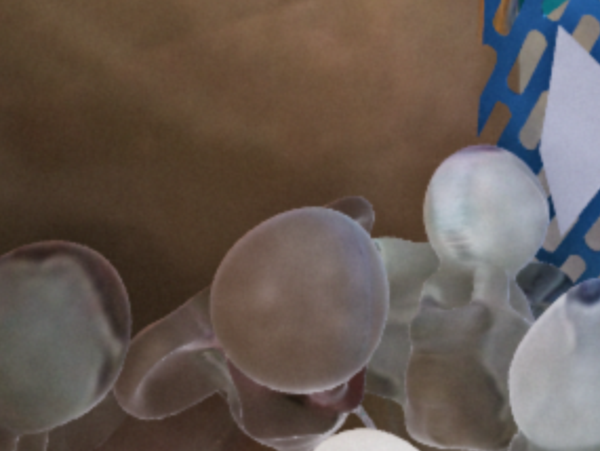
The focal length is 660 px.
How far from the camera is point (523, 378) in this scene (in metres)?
0.176

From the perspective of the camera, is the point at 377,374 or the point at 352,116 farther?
the point at 377,374

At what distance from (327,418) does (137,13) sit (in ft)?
0.404

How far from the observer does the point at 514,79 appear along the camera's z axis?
0.251 metres

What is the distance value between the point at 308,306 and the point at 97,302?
0.176 ft

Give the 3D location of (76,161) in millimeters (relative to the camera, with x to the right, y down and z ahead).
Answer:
(-57, -16, 161)

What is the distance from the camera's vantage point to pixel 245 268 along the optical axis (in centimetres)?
14.5

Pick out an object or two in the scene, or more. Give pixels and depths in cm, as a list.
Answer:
- blue plastic basket (321, 87): 18.9 cm

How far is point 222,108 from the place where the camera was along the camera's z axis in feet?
0.564

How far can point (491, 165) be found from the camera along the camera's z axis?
8.77 inches

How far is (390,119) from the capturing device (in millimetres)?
215

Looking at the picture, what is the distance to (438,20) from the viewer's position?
0.681 feet

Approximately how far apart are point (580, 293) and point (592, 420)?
0.036 meters

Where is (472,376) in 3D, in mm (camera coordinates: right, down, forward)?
(54, 47, 198)

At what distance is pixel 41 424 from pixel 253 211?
0.093 m

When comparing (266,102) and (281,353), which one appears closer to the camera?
(281,353)

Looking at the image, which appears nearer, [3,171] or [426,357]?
[3,171]

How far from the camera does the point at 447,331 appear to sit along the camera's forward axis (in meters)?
0.205
